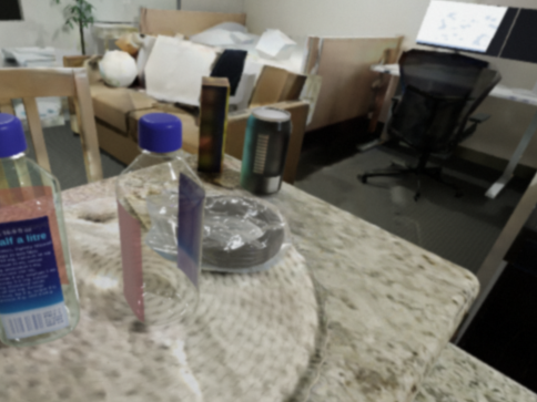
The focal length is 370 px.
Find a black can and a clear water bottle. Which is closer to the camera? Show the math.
Black can: at (270, 163), depth ≈ 52.2 cm
Clear water bottle: at (158, 272), depth ≈ 28.6 cm
Compare the depths: 28.6 < 52.2
Closer to the camera: clear water bottle
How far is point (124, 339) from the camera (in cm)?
31.1
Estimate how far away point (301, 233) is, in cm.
48.3
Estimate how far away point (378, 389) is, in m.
0.297
